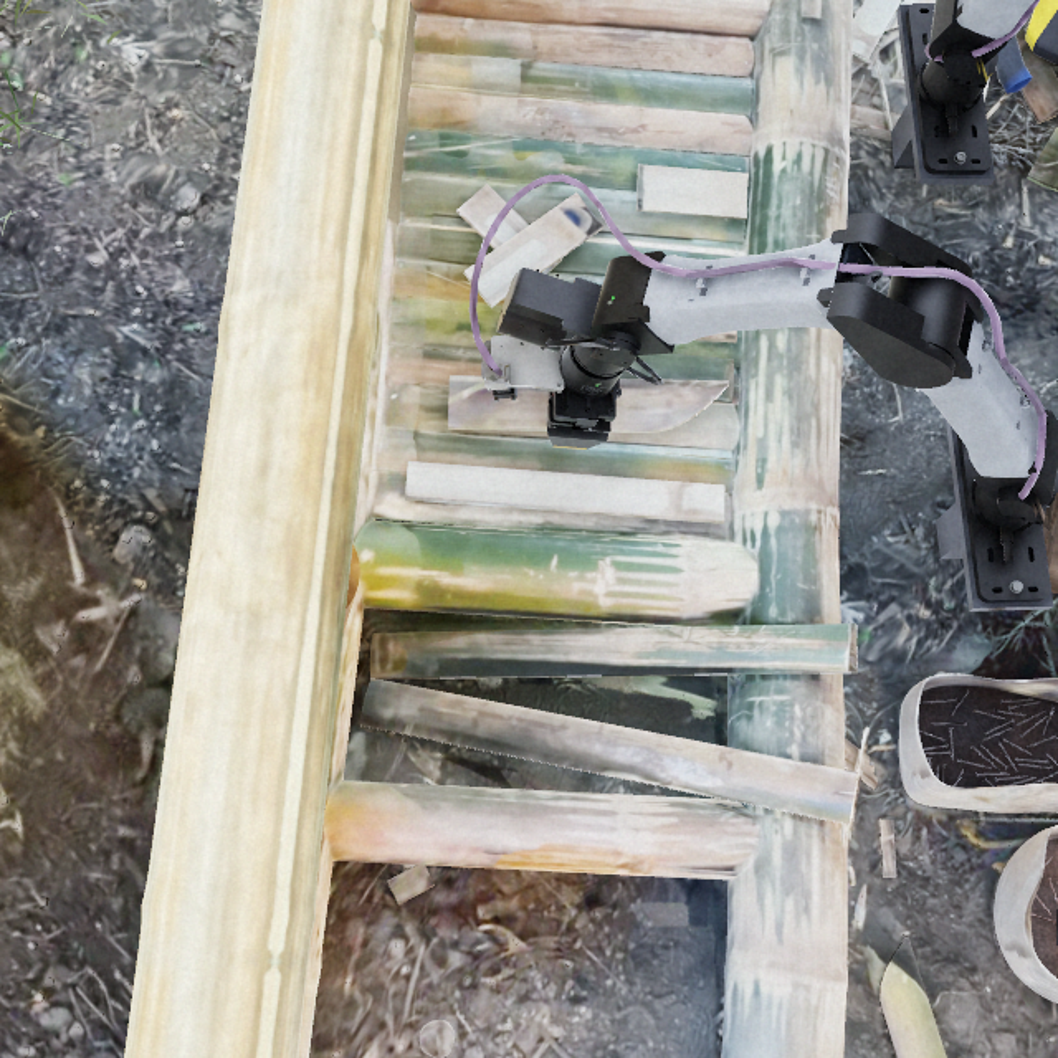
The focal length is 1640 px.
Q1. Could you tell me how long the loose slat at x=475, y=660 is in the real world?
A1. About 0.48 m

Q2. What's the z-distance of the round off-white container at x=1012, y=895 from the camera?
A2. About 1.59 m

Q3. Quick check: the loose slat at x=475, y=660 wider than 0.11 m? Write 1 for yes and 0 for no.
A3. 0

